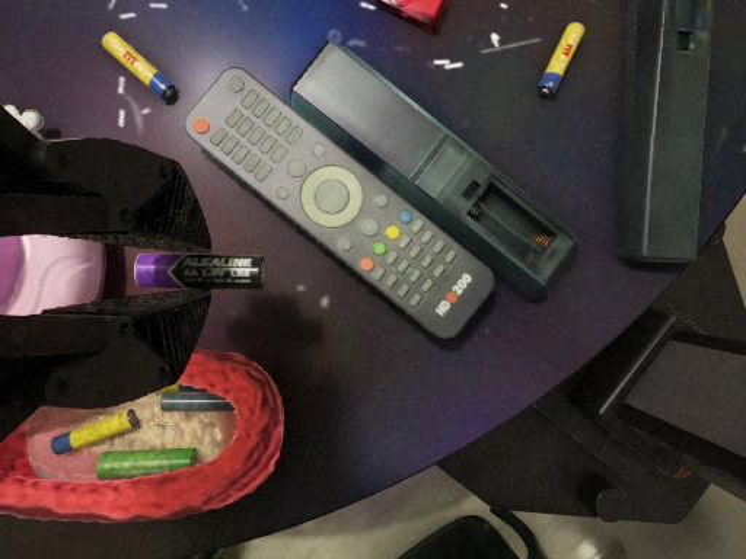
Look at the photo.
Align with the grey button remote at pixel [408, 258]: left or right?
=> right
Align with the slim dark remote at pixel [665, 54]: left or right?
=> right
Align with the yellow battery at pixel [143, 69]: left or right?
=> left
Quick one: in the hand's frame, is the slim dark remote at pixel [665, 54] up or down from the tool line, and how far? A rough figure will do. Spell it out.
=> up by twelve centimetres
Project the fingertip-to-slim dark remote at pixel [665, 54] vector onto the approach axis: how long is it? A rough figure will do. Spell it out.
=> nine centimetres
What vertical offset, in the gripper frame, lies between the yellow battery at pixel [143, 69] and the gripper's approach axis? A rough figure will do. Spell it out.
=> up by eleven centimetres
